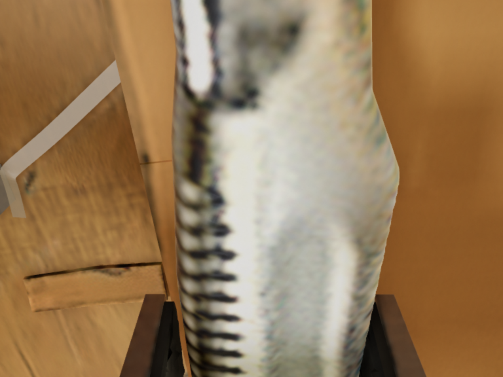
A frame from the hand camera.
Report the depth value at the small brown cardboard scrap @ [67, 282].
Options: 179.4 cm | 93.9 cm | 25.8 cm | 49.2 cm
25.8 cm
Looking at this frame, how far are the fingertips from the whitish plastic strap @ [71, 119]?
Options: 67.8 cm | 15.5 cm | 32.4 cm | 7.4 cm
15.5 cm
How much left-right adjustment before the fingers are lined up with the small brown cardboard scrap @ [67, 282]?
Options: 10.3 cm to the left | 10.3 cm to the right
10.3 cm to the left
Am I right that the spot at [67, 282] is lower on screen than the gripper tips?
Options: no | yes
no
